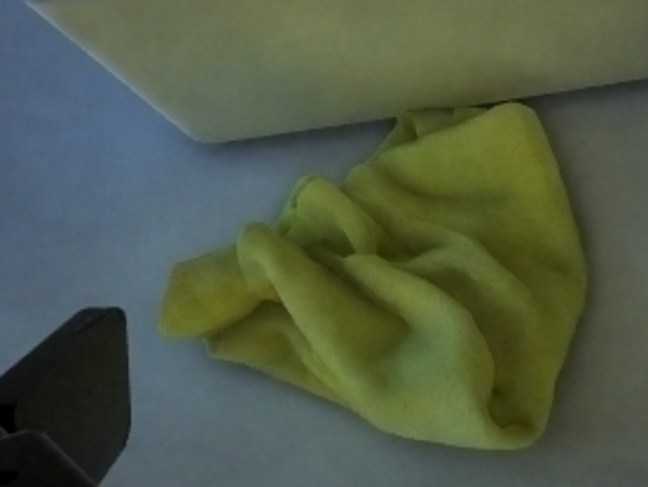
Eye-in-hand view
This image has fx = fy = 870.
(1) Is distance camera to the yellow cloth at pixel (349, 298) smaller than 20 cm? Reply YES or NO.
Solution: NO
(2) How far away does point (532, 340) sit from the point where this was shot? Tell me briefly.
Solution: About 38.9 cm from the camera.
(3) camera to point (455, 441) distance pls
Answer in a sentence.
Solution: I'd estimate 38.5 cm.
(4) hey which is further back, point (338, 364) or point (69, 179)
Tell me briefly.
Solution: Farther: point (69, 179)
